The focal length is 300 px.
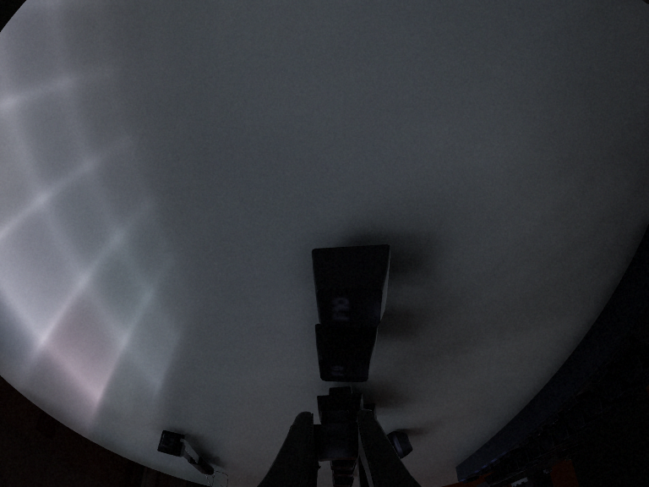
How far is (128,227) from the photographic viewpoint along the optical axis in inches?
2.75

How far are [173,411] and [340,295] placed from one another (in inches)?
5.83

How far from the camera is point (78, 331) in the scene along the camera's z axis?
10.1cm

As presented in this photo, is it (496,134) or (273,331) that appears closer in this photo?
(496,134)

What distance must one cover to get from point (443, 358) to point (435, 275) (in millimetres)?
45

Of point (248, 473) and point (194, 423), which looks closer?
point (194, 423)

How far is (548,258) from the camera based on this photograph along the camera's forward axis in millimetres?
76

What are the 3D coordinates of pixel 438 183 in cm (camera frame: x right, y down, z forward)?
(2.5, -1.3, 6.3)

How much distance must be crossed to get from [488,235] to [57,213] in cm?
12.4

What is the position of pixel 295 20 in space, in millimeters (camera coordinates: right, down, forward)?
(-5, -40, 44)

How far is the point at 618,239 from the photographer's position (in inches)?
2.81

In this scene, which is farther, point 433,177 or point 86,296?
point 86,296

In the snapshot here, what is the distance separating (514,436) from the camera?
0.482ft

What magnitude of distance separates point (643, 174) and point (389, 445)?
11.3 centimetres

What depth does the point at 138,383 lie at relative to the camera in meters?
0.123

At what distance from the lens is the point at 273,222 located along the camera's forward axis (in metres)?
0.069

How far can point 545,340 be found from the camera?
0.102 m
